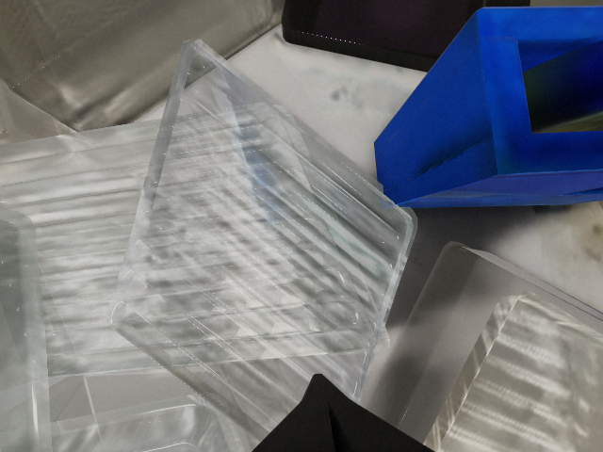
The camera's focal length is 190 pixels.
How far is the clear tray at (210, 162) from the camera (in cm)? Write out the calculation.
Physical size ≈ 15.1 cm
Edge pixels: (146, 176), (375, 353)
Apparent size = √((375 - 146)² + (353 - 176)²) = 289 px
Depth = focal length · physical size / apparent size = 190 · 15.1 / 289 = 9.9 cm
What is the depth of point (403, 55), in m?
0.131
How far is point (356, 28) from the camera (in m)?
0.132
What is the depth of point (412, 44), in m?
0.130
